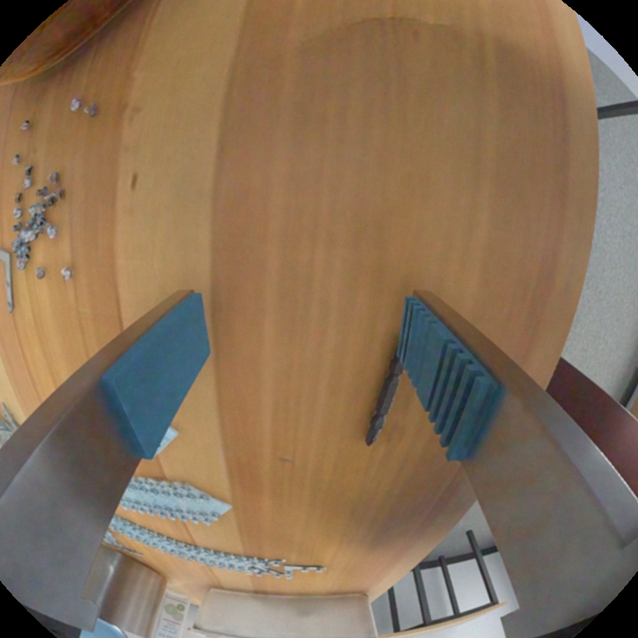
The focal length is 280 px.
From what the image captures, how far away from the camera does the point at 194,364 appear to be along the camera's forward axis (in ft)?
0.241

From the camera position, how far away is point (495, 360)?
0.044 metres

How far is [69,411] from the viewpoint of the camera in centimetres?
2.8

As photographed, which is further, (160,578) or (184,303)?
(160,578)

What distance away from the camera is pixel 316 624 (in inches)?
8.01

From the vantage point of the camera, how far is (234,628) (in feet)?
0.619

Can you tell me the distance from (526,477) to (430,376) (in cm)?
3.4

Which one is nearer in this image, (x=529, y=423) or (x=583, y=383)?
(x=529, y=423)

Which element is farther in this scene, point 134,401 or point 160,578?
point 160,578

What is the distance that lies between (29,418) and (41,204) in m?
0.132

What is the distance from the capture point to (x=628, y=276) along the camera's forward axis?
2.721ft

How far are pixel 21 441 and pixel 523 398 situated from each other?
0.073 m

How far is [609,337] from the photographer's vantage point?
0.952 m

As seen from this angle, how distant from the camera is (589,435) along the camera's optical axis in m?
0.181

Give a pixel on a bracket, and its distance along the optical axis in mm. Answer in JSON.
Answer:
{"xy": [170, 488], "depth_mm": 143}

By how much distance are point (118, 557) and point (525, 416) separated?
0.481 m

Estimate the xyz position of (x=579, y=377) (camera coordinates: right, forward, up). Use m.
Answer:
(0.371, 0.270, -0.081)

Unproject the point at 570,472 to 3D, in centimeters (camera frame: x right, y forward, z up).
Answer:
(3.0, 2.0, -1.8)
